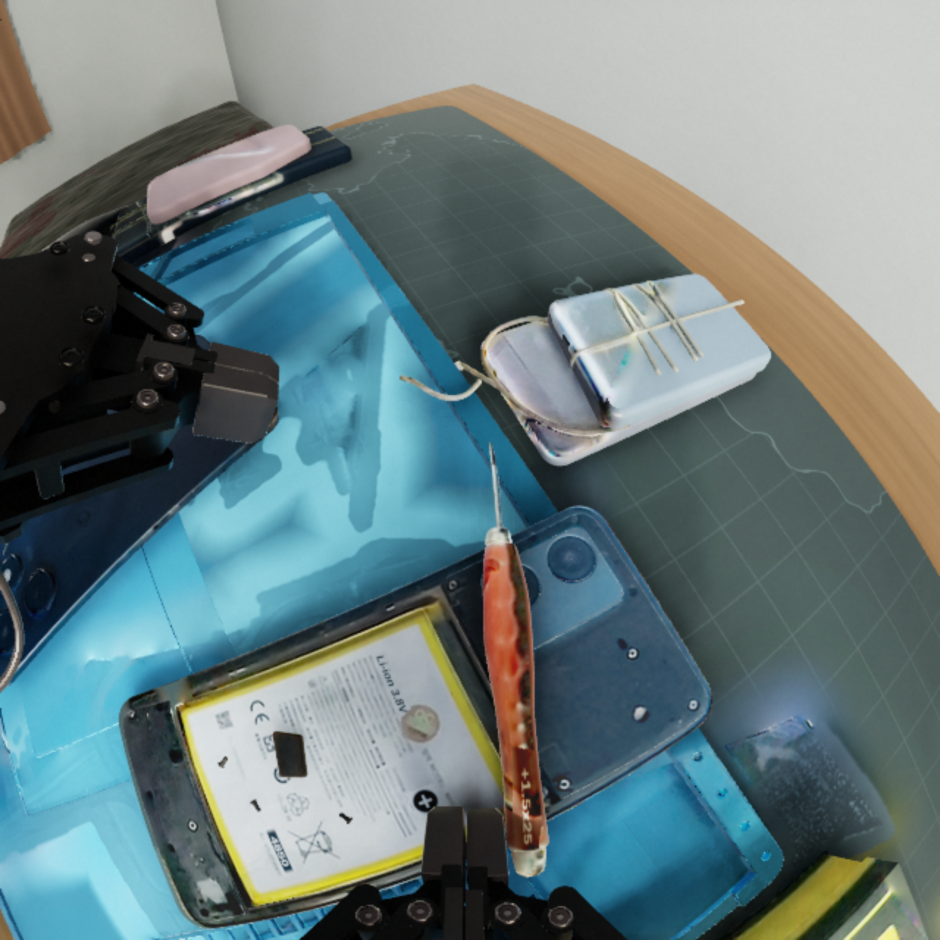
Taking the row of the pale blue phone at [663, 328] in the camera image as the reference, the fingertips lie below it.
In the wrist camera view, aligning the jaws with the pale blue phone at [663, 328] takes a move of 78 mm to the right and 114 mm up.
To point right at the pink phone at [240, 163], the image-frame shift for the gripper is up.
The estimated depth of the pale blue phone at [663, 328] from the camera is 176 mm.
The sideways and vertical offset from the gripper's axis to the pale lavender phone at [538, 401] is 25 mm to the right and 84 mm up.
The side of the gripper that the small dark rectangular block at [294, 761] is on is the left.
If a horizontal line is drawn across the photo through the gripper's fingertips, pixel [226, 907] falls below it.
